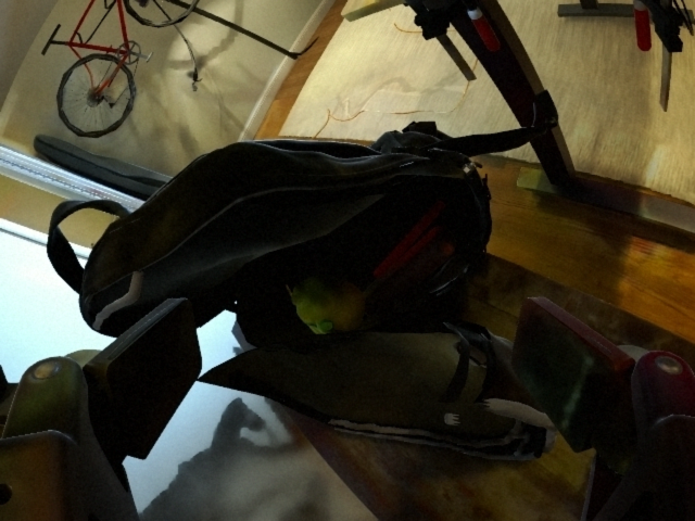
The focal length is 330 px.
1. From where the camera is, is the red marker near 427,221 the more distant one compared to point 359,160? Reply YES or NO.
YES
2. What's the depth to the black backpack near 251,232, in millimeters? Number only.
190
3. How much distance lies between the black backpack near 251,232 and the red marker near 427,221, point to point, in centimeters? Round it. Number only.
25
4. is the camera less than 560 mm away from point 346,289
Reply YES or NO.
YES
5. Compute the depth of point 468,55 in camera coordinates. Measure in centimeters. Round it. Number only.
140
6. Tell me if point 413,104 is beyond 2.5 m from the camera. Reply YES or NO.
NO
